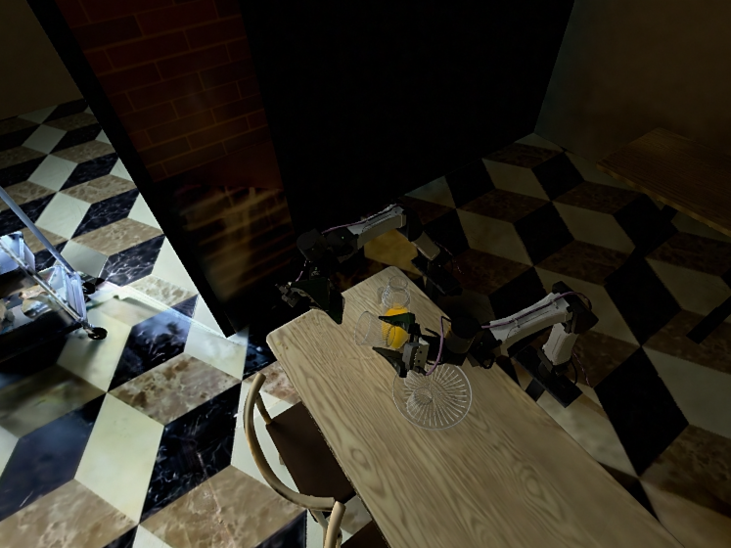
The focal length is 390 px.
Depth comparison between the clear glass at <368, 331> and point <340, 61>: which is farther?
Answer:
Comparing point <340, 61> and the clear glass at <368, 331>, the more distant object is point <340, 61>.
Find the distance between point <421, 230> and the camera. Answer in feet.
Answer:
The depth of point <421, 230> is 4 ft.
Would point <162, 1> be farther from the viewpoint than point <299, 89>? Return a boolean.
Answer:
false
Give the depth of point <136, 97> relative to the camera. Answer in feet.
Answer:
The scene depth at point <136, 97> is 4 ft.
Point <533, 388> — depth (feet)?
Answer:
Looking through the camera, point <533, 388> is about 4 ft away.
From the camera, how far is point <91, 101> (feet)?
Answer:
Seen from the camera, point <91, 101> lies at a depth of 4 ft.
